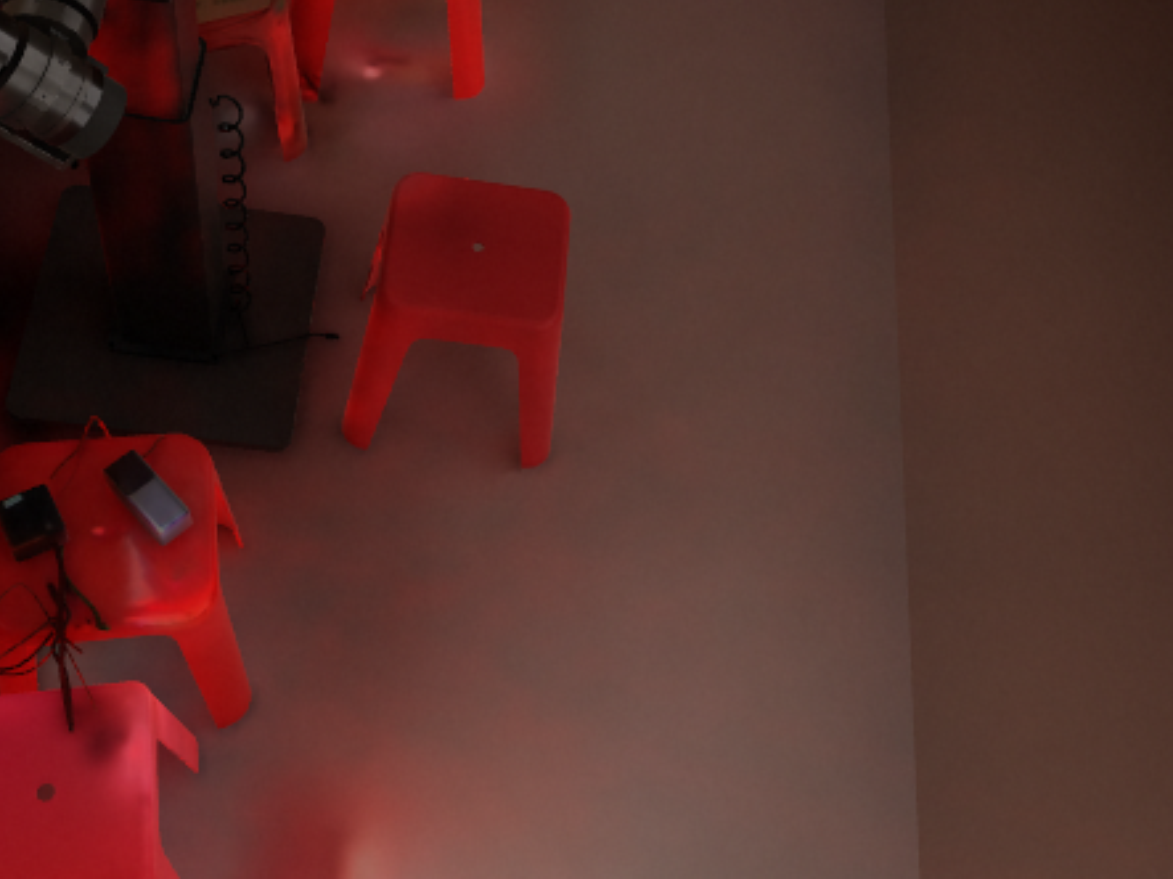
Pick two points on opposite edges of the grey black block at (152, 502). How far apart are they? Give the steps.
True size ≈ 13.8 cm
Edge pixels: (114, 460), (179, 532)
Apparent size = √((179 - 114)² + (532 - 460)²) = 97 px
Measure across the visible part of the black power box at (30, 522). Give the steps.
True size ≈ 8.8 cm
Edge pixels: (18, 494), (44, 553)
Apparent size = √((44 - 18)² + (553 - 494)²) = 64 px
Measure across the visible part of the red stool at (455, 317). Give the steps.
True size ≈ 30.6 cm
Edge pixels: (371, 308), (561, 330)
Apparent size = √((561 - 371)² + (330 - 308)²) = 191 px
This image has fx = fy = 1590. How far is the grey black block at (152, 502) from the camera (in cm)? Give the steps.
Distance from the camera = focal length · true size / apparent size = 1590 · 13.8 / 97 = 226.2 cm
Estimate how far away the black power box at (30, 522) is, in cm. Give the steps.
Distance from the camera = focal length · true size / apparent size = 1590 · 8.8 / 64 = 218.6 cm
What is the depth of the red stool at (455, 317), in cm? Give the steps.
Distance from the camera = focal length · true size / apparent size = 1590 · 30.6 / 191 = 254.7 cm
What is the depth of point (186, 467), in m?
2.32
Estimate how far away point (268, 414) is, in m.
2.82
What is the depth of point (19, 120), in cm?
164.2
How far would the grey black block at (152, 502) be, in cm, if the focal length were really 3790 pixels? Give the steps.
Distance from the camera = focal length · true size / apparent size = 3790 · 13.8 / 97 = 539.2 cm
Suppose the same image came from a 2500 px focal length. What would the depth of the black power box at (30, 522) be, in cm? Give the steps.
Distance from the camera = focal length · true size / apparent size = 2500 · 8.8 / 64 = 343.8 cm
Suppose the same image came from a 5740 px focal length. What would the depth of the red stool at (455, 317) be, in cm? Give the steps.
Distance from the camera = focal length · true size / apparent size = 5740 · 30.6 / 191 = 919.6 cm
